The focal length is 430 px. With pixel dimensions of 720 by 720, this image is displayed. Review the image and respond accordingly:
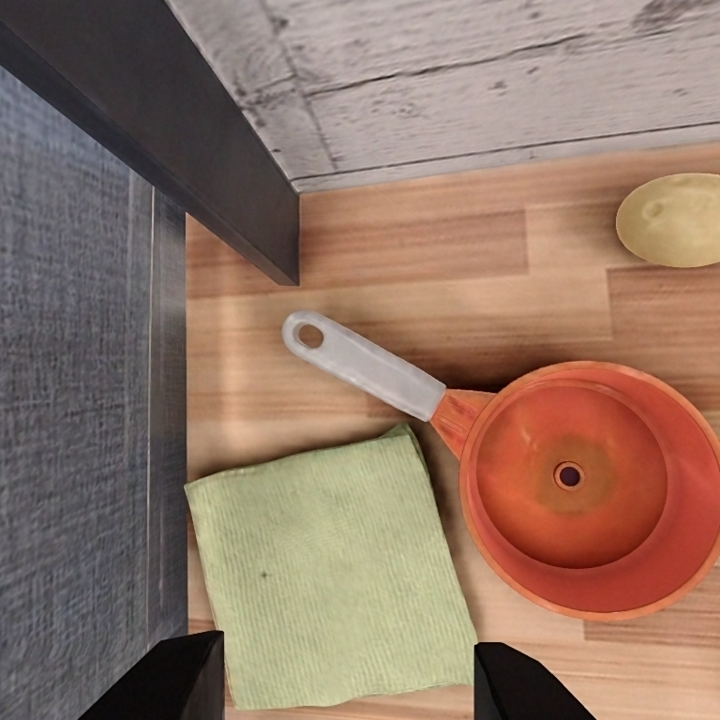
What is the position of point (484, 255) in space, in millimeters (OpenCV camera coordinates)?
(54, -46, 186)

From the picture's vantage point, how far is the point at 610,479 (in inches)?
6.61

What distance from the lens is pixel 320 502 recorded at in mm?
174

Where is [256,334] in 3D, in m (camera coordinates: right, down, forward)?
(-0.049, -0.012, 0.202)

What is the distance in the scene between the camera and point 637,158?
178 millimetres

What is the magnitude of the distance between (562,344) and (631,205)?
0.185 ft

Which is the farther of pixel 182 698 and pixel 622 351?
pixel 622 351

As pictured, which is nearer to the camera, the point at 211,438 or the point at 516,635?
the point at 516,635

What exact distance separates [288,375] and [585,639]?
0.533 feet

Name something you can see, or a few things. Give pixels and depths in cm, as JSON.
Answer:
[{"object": "yellow potato", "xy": [647, 226], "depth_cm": 15.2}, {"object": "orange pan", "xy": [609, 471], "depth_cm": 16.8}, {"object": "green towel", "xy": [317, 598], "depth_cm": 17.4}]

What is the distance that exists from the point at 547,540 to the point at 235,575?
129 millimetres

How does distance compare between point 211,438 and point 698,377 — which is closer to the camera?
point 698,377

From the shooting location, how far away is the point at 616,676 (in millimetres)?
165

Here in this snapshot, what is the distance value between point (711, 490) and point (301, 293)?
0.174m

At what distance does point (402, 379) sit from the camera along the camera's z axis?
15.8cm

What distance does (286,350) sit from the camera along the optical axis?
0.199 meters

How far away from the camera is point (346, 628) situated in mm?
170

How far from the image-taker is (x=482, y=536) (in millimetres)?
157
